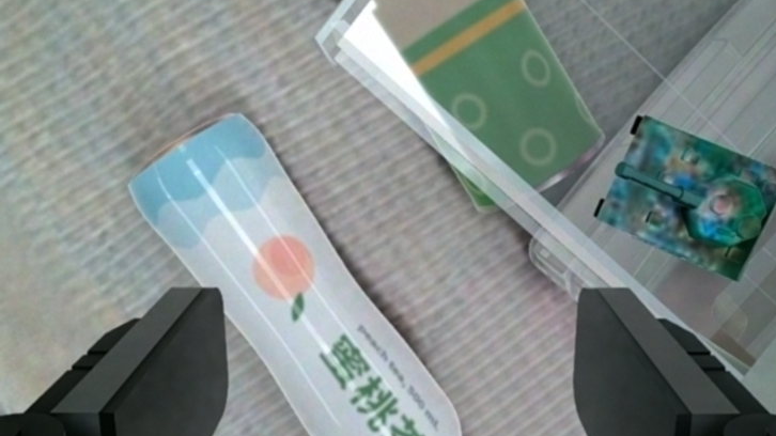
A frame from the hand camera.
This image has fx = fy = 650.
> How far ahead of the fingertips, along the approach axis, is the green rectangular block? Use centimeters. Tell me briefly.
About 8.3 centimeters.
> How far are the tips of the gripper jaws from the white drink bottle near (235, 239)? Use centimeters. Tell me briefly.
The white drink bottle near (235, 239) is 17.8 centimeters away.
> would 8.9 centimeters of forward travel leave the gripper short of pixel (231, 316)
Yes
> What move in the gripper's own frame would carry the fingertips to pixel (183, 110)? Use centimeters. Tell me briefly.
Move 11.0 centimeters left, 1.1 centimeters up and 22.1 centimeters forward.
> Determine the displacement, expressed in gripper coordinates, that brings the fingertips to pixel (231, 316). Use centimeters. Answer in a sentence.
The gripper should go 7.6 centimeters left, 7.2 centimeters down and 16.7 centimeters forward.
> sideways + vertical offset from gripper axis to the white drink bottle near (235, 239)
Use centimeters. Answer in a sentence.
It's 7.0 centimeters left and 3.4 centimeters down in the gripper's frame.
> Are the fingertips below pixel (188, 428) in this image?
No.
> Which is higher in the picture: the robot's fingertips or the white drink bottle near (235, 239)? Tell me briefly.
In the picture, the white drink bottle near (235, 239) appears higher than the robot's fingertips.
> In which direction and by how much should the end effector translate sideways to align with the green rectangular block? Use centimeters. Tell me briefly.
Close to 7.8 centimeters right.
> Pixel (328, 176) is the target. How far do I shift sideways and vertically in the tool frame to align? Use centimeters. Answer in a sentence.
It's 4.0 centimeters left and 2.2 centimeters down in the gripper's frame.
